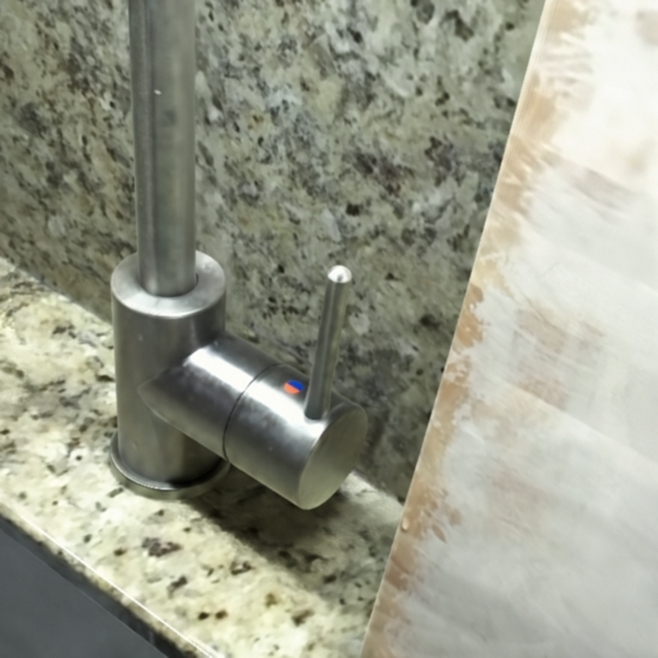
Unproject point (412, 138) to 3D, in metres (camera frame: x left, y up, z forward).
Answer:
(-0.031, 0.071, 0.474)

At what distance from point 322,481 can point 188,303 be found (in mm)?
91

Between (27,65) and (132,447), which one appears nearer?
(132,447)

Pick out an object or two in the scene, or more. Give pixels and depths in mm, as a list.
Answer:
- faucet spout (175, 40): 451 mm

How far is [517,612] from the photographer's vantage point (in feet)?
1.42

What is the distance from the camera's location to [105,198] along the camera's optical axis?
61.7 centimetres

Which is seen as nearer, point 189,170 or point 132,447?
point 189,170

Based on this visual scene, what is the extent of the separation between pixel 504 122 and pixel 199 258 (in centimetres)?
15.9

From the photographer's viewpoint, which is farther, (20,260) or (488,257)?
(20,260)

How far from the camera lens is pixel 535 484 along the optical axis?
0.41 m

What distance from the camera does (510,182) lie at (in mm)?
381

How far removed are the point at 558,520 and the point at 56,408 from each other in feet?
0.96

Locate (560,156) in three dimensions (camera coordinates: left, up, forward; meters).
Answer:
(-0.067, 0.050, 0.368)

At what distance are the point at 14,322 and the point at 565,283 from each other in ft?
1.21

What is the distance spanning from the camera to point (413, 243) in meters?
0.50

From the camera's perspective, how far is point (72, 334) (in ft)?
2.17

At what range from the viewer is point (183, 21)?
449 mm

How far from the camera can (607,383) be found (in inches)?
15.06
